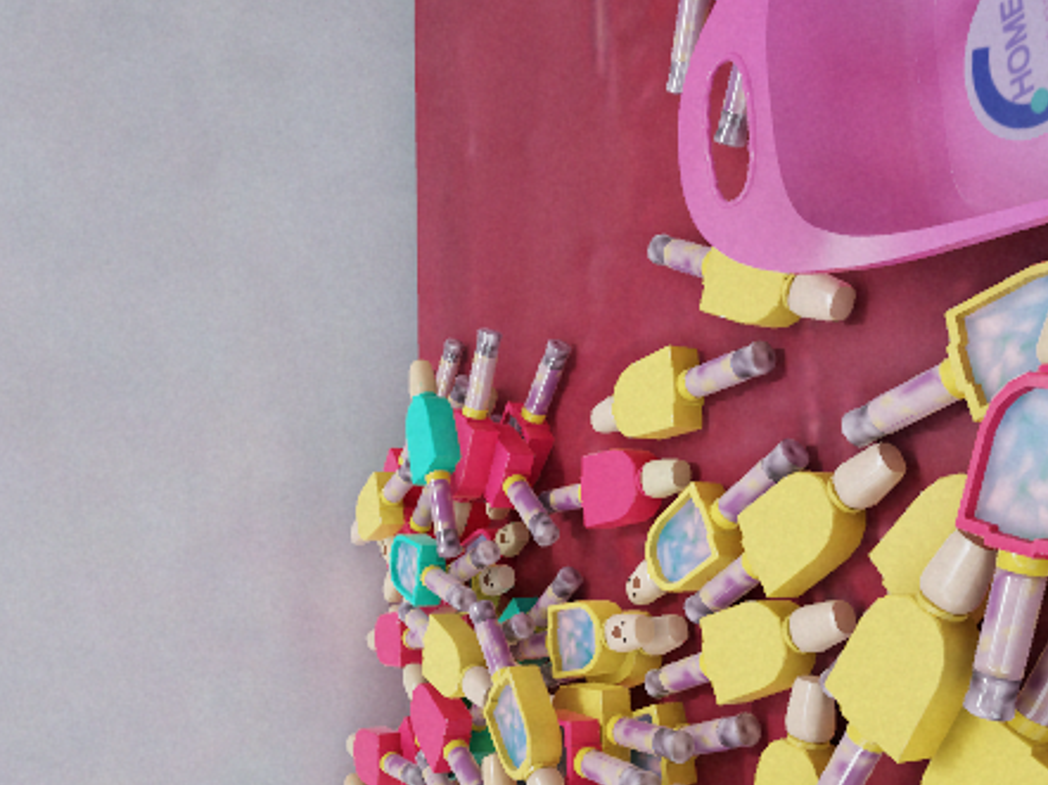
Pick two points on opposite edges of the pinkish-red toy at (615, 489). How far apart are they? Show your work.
True span ≈ 5.8 cm
Endpoints: (607, 450), (623, 524)
Apparent span = √((623 − 607)² + (524 − 450)²) = 76 px
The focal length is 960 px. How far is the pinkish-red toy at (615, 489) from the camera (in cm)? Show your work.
Distance from the camera = focal length × true span ÷ apparent span = 960 × 5.8 ÷ 76 = 73.3 cm
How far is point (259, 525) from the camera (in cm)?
104.9
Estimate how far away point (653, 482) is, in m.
0.69
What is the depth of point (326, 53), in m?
1.10
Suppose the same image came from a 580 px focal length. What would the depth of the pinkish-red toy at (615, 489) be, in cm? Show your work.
Distance from the camera = focal length × true span ÷ apparent span = 580 × 5.8 ÷ 76 = 44.3 cm
